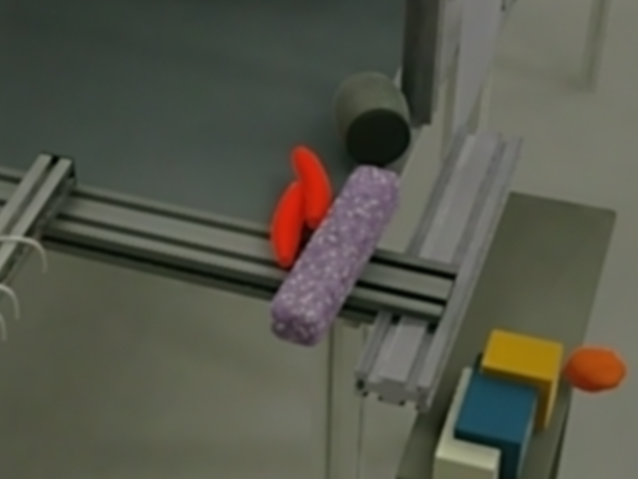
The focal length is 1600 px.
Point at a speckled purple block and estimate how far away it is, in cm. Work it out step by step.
Pixel: (319, 282)
Edges: (311, 241), (361, 271)
Apparent size = √((361 − 311)² + (271 − 241)²) = 58 px
Actual size ≈ 4.8 cm
Distance = focal length × actual size / apparent size = 1600 × 4.8 / 58 = 132.4 cm
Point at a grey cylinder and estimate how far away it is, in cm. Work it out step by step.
Pixel: (369, 132)
Edges: (356, 74), (386, 164)
Apparent size = √((386 − 356)² + (164 − 74)²) = 95 px
Actual size ≈ 8.2 cm
Distance = focal length × actual size / apparent size = 1600 × 8.2 / 95 = 138.1 cm
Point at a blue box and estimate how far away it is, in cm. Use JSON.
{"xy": [478, 420], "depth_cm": 119.6}
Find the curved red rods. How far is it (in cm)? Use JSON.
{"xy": [294, 206], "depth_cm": 130.8}
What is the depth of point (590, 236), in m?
1.391
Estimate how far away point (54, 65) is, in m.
1.498
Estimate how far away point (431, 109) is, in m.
1.393
